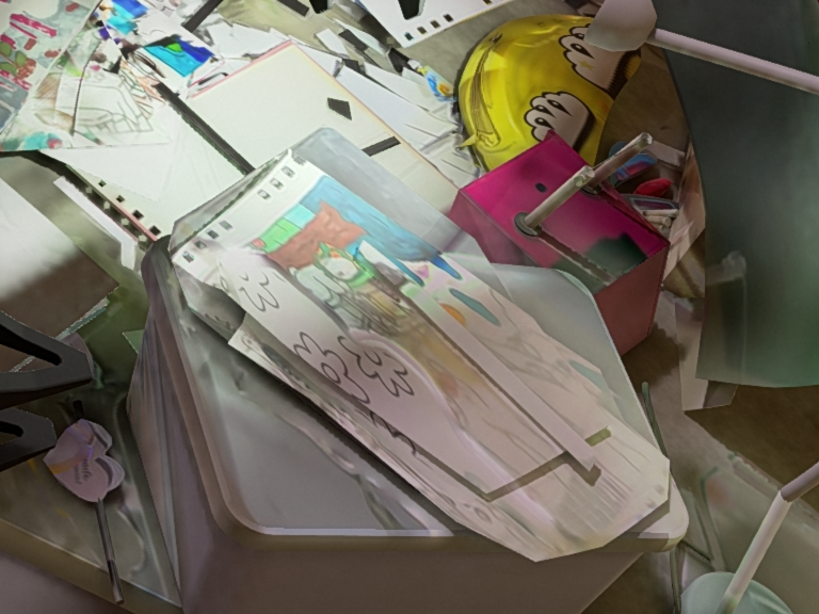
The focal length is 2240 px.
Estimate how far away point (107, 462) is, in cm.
112.1
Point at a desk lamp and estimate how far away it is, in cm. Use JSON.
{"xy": [747, 598], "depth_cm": 127.6}
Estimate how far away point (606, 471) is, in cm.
113.8
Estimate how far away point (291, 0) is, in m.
1.468
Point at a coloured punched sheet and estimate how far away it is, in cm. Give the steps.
Pixel: (389, 272)
Opposite edges: (361, 242), (594, 463)
Size in pixels = √((594 − 361)² + (463 − 242)²) = 321 px
Physical size ≈ 16.5 cm
Distance = focal length × physical size / size in pixels = 2240 × 16.5 / 321 = 115.1 cm
